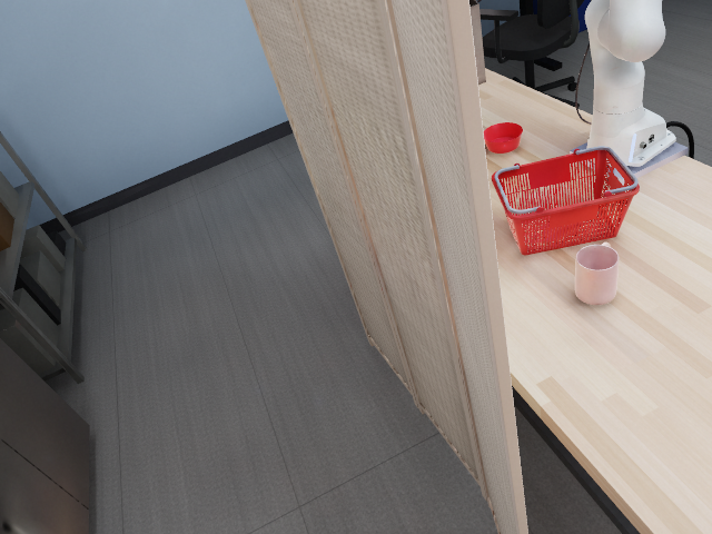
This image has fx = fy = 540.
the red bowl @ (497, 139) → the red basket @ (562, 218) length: 58 cm.
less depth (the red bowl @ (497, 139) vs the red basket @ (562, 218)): The red basket.
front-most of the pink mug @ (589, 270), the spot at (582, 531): The pink mug @ (589, 270).
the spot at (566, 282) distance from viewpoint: 118 cm.
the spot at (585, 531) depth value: 152 cm.
